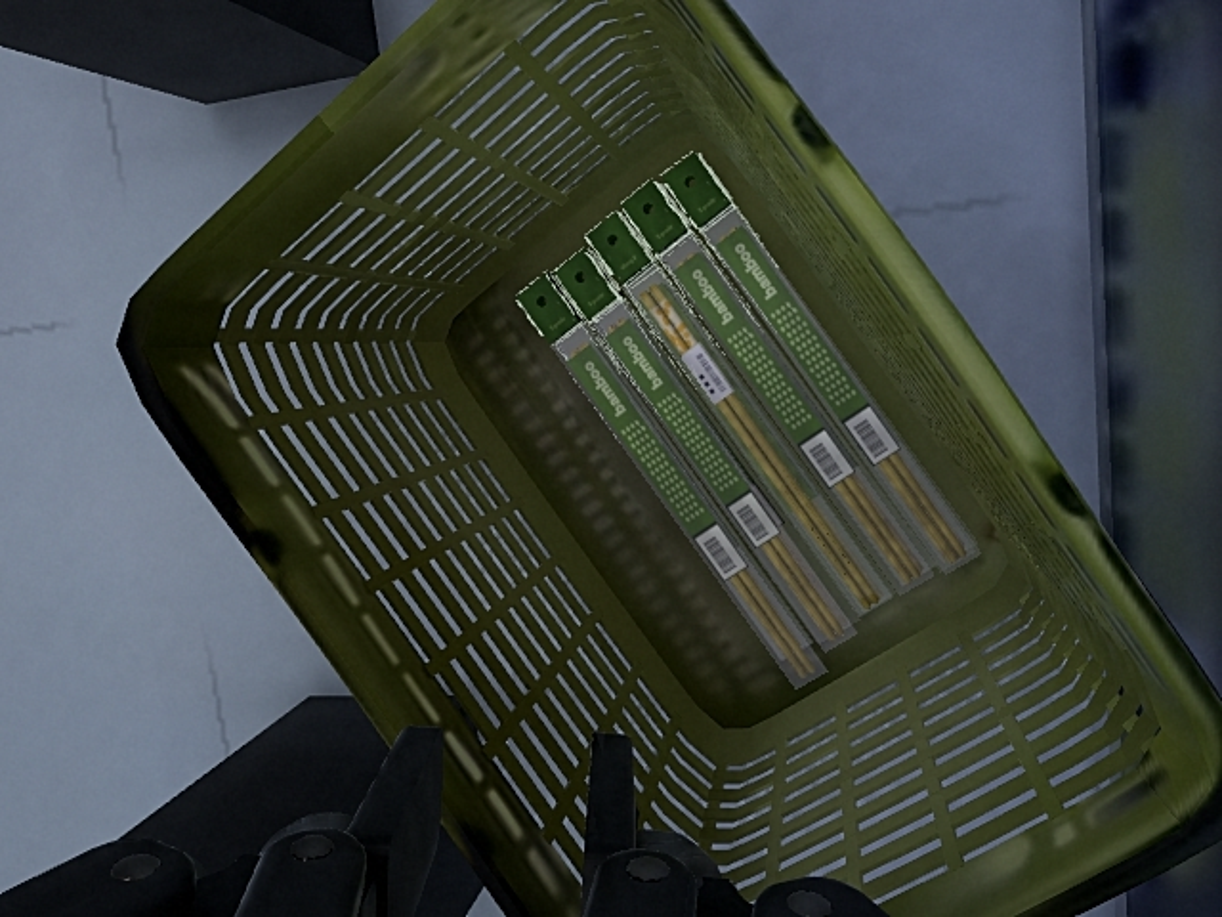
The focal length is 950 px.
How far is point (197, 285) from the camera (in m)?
0.42
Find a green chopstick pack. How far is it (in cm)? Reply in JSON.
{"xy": [692, 524], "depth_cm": 59.4}
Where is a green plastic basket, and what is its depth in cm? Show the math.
Position in the image: (871, 295)
Endpoints: (383, 739), (966, 322)
Apparent size = √((966 − 383)² + (739 − 322)²) = 717 px
Real size ≈ 29.8 cm
Depth = focal length × real size ÷ apparent size = 950 × 29.8 ÷ 717 = 39.5 cm
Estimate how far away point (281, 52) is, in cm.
55.4
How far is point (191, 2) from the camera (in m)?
0.46
